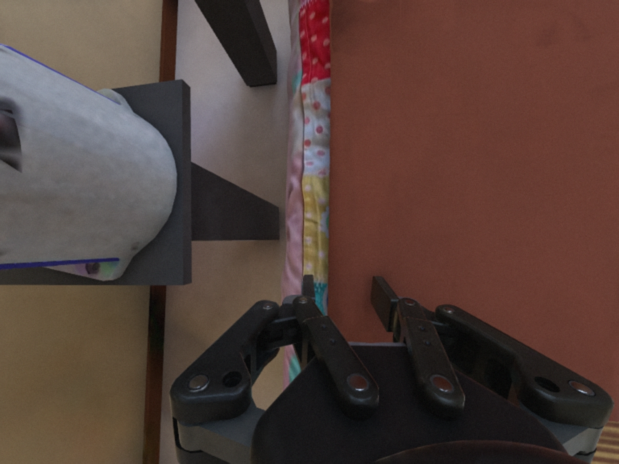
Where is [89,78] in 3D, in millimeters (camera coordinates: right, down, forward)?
(-578, -404, 577)

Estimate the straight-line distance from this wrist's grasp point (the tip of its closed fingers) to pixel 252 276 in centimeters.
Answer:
66.8

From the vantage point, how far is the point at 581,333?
15.9cm

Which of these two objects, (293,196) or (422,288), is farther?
(293,196)

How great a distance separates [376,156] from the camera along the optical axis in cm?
18.4

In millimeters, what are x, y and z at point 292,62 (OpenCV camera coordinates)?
(-19, -194, 251)

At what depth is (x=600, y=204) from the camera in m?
0.16

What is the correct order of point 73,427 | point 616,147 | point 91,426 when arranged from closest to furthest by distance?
point 616,147 → point 73,427 → point 91,426

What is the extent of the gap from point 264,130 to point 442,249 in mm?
776

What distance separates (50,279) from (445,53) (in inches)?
16.83

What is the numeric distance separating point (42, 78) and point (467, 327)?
0.29m

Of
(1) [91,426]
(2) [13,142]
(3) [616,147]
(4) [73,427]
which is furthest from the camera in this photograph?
(1) [91,426]

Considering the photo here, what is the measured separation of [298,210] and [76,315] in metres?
0.71

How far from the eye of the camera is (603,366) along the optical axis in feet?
0.51

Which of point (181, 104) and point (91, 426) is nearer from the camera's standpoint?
point (181, 104)

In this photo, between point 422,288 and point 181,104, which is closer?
point 422,288

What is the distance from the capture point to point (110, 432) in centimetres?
64.4

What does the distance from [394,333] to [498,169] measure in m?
0.15

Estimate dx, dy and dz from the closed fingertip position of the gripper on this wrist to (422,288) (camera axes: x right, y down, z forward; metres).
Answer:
(0.066, 0.004, 0.008)

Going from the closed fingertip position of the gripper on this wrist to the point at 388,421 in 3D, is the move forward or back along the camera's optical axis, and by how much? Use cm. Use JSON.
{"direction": "back", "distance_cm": 10.7}

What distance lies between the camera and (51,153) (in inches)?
5.09

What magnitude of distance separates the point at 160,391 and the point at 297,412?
1.07m

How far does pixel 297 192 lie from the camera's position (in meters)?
0.22

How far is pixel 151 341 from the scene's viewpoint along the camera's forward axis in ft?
2.51

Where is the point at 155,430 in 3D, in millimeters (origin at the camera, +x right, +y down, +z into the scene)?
(-554, 716, 791)

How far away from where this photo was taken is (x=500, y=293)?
16.8cm

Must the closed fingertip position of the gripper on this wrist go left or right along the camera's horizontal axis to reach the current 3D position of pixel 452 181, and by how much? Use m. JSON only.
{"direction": "right", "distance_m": 0.089}
